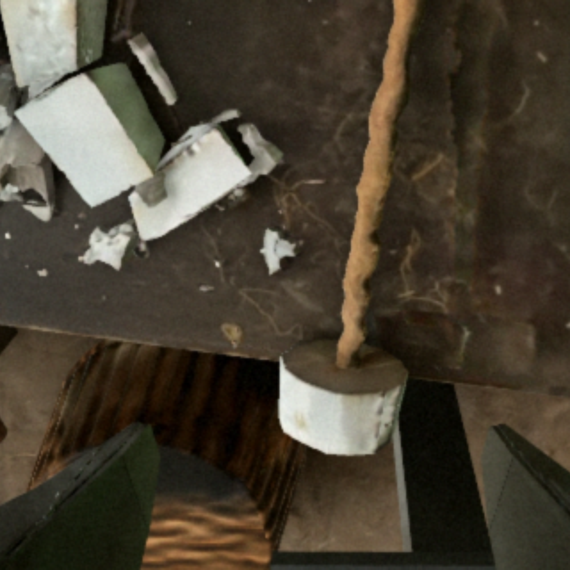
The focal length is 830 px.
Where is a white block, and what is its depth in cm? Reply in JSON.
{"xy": [93, 104], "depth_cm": 35.2}
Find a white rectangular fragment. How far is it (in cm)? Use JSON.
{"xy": [191, 173], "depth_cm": 37.6}
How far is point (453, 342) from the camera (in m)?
0.432
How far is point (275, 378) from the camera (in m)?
0.928
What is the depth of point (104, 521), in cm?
11.9
